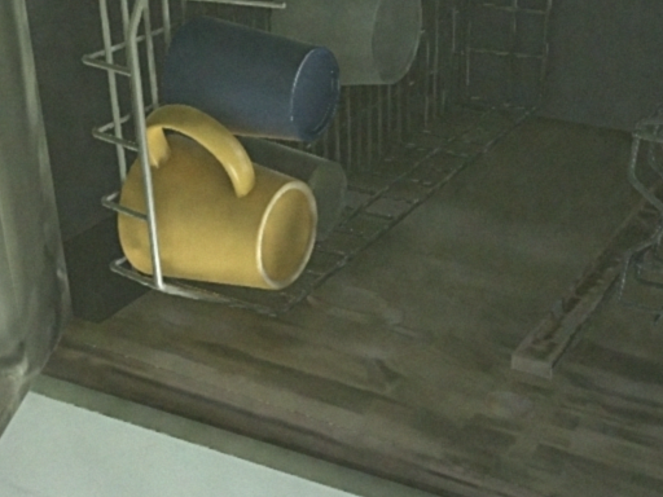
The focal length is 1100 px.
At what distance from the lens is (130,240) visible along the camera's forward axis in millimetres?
680

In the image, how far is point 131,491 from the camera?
2.330 ft

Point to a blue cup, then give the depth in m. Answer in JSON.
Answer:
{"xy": [200, 71], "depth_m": 0.674}

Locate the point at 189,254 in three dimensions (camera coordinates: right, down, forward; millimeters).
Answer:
(-85, 4, 666)

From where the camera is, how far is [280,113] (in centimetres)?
65.8

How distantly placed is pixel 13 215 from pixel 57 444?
0.564ft

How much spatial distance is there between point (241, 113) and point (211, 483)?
225mm

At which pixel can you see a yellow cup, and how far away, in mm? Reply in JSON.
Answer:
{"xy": [268, 245], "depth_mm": 660}

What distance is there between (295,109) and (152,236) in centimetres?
11.4

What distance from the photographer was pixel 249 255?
64.7 cm

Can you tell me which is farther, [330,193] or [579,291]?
[330,193]

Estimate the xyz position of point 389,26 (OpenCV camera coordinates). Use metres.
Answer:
(0.041, -0.155, 0.775)

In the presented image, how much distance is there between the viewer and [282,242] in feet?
2.209

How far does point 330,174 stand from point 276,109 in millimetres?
108

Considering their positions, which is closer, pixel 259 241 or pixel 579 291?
pixel 259 241

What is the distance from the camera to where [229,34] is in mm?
679

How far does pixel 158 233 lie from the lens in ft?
2.193

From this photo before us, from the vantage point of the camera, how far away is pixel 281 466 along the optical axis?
0.634 metres
